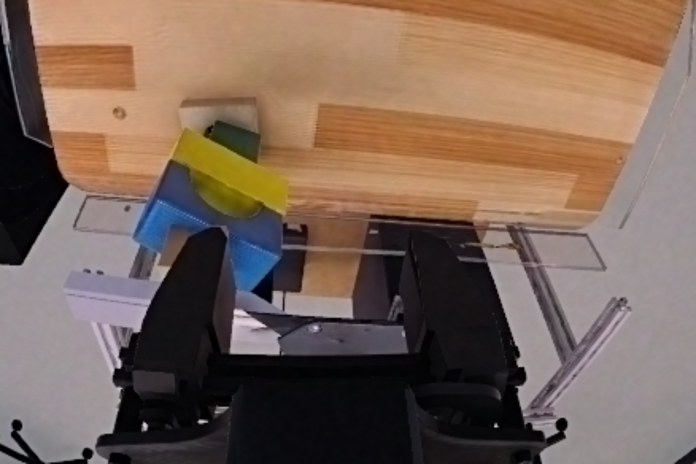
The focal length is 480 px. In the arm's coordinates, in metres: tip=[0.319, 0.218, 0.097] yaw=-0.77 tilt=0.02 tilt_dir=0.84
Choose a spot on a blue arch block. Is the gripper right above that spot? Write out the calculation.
Blue arch block: pixel (256, 231)
Spot straight below the gripper: (316, 67)
Gap right in the image ~ -0.026 m
Gap up in the image ~ -0.038 m
Image right, in the arm's axes = (cos(yaw), sin(yaw)) = (cos(-0.77), sin(-0.77)) = (0.718, -0.696)
Image up, in the arm's axes = (-sin(yaw), cos(yaw)) = (0.696, 0.718)
Move = gap right * image right + gap up * image up = -0.026 * (0.718, -0.696) + (-0.038) * (0.696, 0.718) = (-0.045, -0.009) m
Target = tip + move = (0.319, 0.218) + (-0.045, -0.009) = (0.274, 0.209) m
Distance to move = sqrt((-0.045)**2 + (-0.009)**2) = 0.046 m
Lined up (within 0.02 m)? 0.046 >= 0.02, so no
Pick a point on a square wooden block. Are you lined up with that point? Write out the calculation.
Square wooden block: pixel (197, 113)
Spot straight below the gripper: (316, 67)
Gap right in the image ~ -0.066 m
Gap up in the image ~ -0.022 m
Image right, in the arm's axes = (cos(yaw), sin(yaw)) = (cos(-0.77), sin(-0.77)) = (0.718, -0.696)
Image up, in the arm's axes = (-sin(yaw), cos(yaw)) = (0.696, 0.718)
Move = gap right * image right + gap up * image up = -0.066 * (0.718, -0.696) + (-0.022) * (0.696, 0.718) = (-0.063, 0.030) m
Target = tip + move = (0.319, 0.218) + (-0.063, 0.030) = (0.256, 0.248) m
Distance to move = sqrt((-0.063)**2 + 0.030**2) = 0.070 m
Lined up (within 0.02 m)? 0.070 >= 0.02, so no
